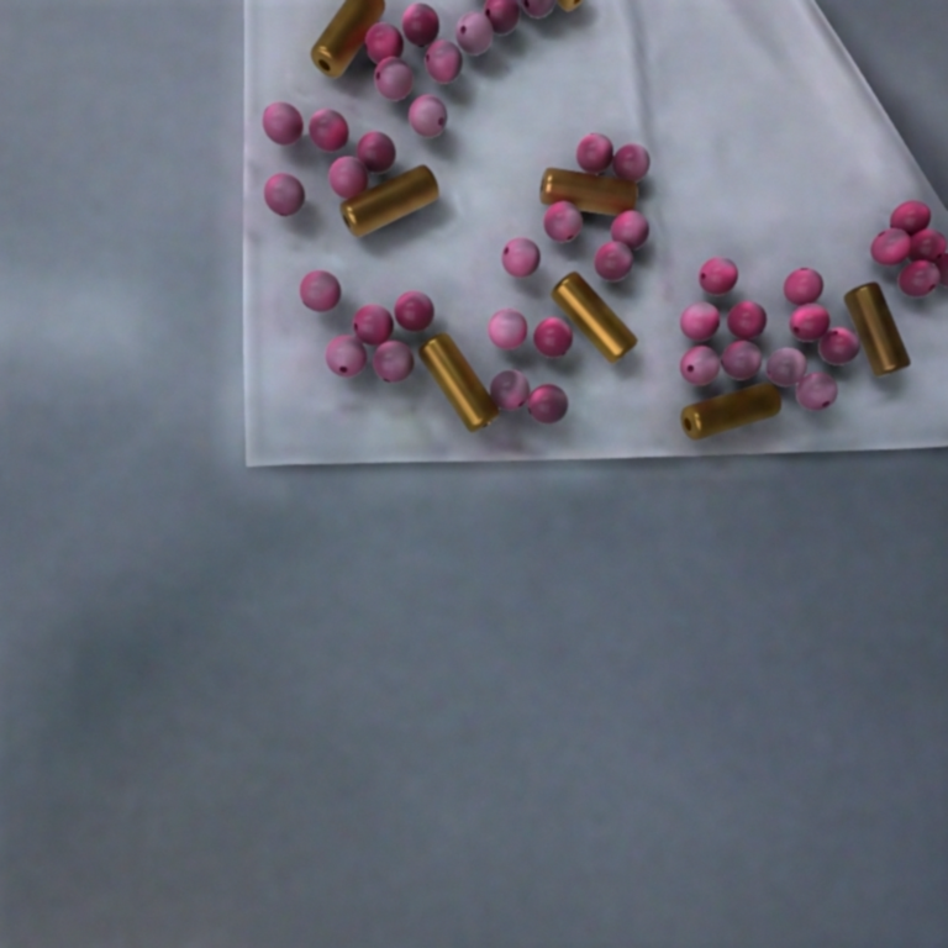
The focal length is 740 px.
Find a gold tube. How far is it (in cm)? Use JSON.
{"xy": [586, 303], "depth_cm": 14.5}
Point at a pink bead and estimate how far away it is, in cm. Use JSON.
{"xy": [902, 219], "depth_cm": 16.0}
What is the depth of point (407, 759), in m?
0.136
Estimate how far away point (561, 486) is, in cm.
14.8
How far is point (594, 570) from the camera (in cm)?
14.6
